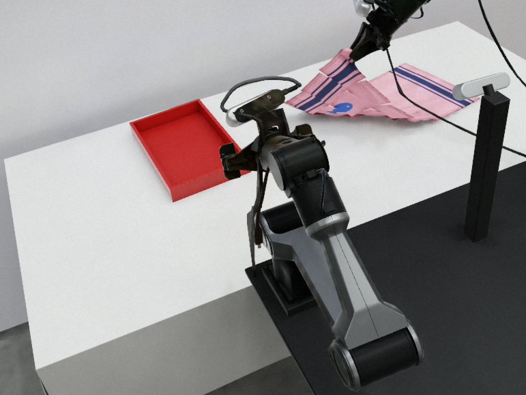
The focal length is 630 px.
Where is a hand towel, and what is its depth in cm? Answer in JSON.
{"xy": [314, 101], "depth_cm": 149.2}
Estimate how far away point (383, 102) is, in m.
1.437
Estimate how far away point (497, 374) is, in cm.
90.0
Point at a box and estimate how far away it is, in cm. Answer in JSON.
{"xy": [191, 137], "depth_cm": 158.8}
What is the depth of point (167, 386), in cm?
124.5
